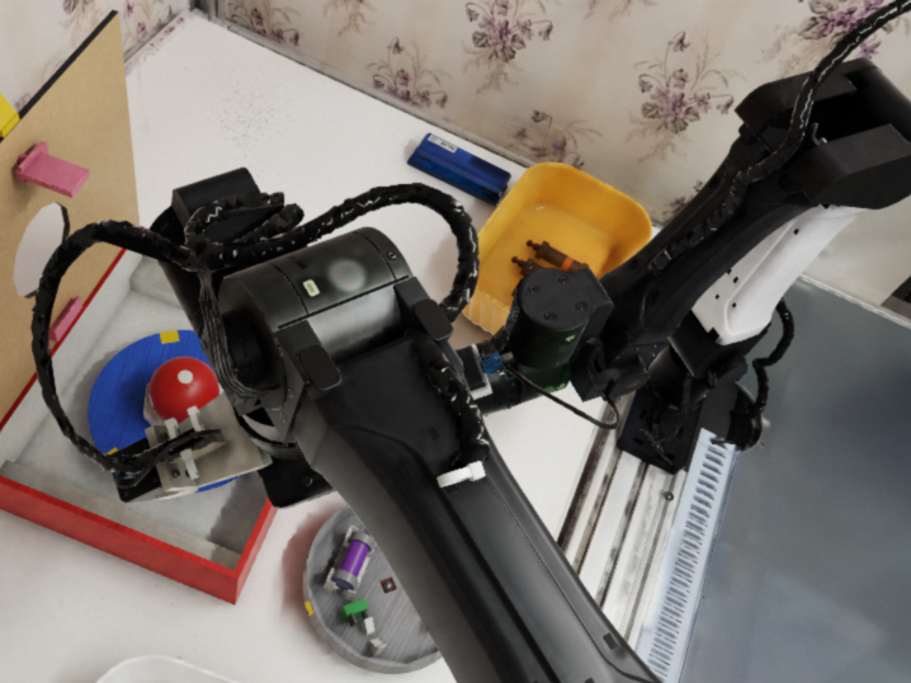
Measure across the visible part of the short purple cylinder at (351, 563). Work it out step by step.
Physical size ≈ 5.1 cm
Endpoints: (341, 587), (365, 533)
Size in pixels = √((365 - 341)² + (587 - 533)²) = 59 px
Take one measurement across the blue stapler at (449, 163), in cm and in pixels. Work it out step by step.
Physical size ≈ 12.1 cm
Endpoints: (416, 147), (504, 191)
Size in pixels = √((504 - 416)² + (191 - 147)²) = 98 px
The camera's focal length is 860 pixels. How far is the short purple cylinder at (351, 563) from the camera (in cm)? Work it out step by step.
Distance = focal length · physical size / size in pixels = 860 · 5.1 / 59 = 74.3 cm
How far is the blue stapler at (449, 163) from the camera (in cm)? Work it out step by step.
Distance = focal length · physical size / size in pixels = 860 · 12.1 / 98 = 106.2 cm
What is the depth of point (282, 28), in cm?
122.3
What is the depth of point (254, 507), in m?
0.801
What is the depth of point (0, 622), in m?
0.716
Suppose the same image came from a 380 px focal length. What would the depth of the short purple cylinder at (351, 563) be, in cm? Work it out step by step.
Distance = focal length · physical size / size in pixels = 380 · 5.1 / 59 = 32.8 cm
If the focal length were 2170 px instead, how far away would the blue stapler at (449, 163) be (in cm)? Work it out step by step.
Distance = focal length · physical size / size in pixels = 2170 · 12.1 / 98 = 267.9 cm
